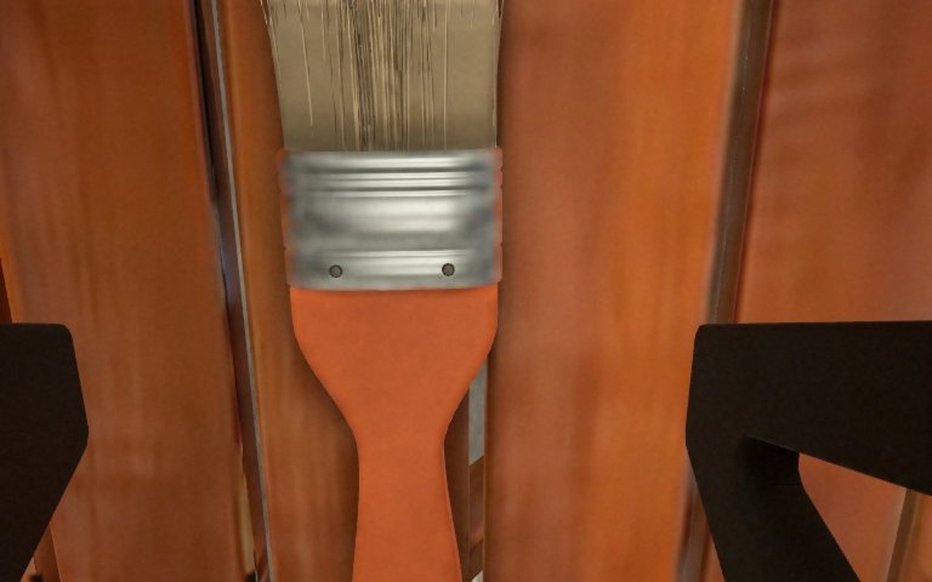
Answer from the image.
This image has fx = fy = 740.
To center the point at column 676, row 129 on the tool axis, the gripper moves 0.044 metres to the right and 0.022 metres up.
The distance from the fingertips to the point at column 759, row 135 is 0.081 metres.
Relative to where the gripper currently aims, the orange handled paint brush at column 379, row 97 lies 0.004 metres to the left and 0.028 metres up.
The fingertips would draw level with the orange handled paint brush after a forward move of 0.041 metres.
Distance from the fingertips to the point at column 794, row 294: 0.086 metres.
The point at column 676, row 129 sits 0.124 metres from the camera.
